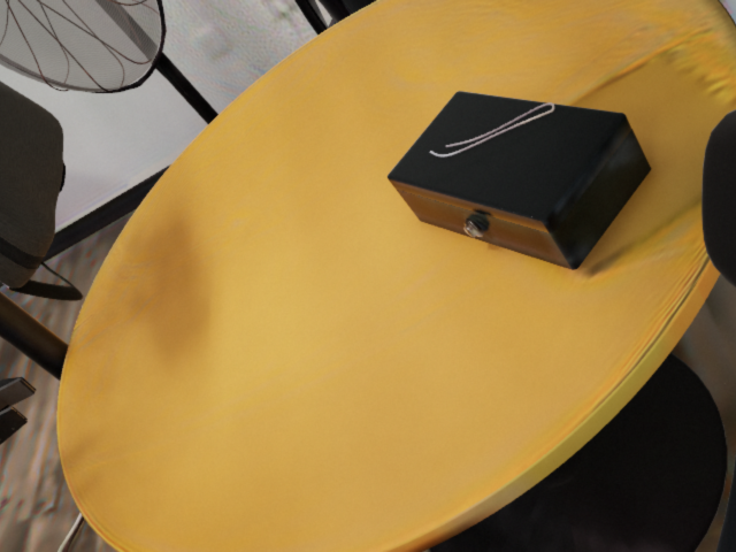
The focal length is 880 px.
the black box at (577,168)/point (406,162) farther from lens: point (406,162)
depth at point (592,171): 33.5 in
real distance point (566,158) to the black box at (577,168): 0.9 in
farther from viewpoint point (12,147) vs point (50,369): point (50,369)
